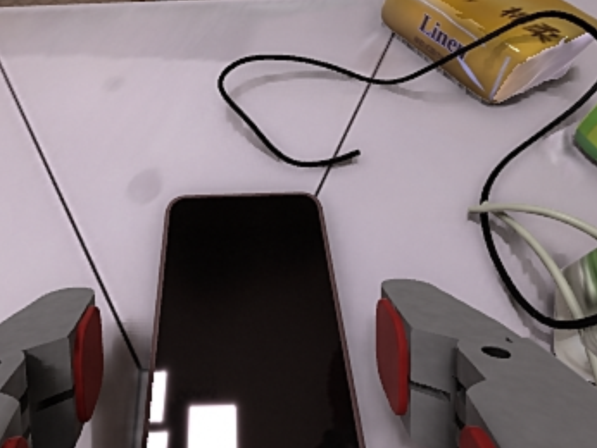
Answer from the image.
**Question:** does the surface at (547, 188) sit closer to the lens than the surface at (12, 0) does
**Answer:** yes

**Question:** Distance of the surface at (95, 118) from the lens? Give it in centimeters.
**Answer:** 24

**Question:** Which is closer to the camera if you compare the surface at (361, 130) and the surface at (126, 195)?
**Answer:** surface at (126, 195)

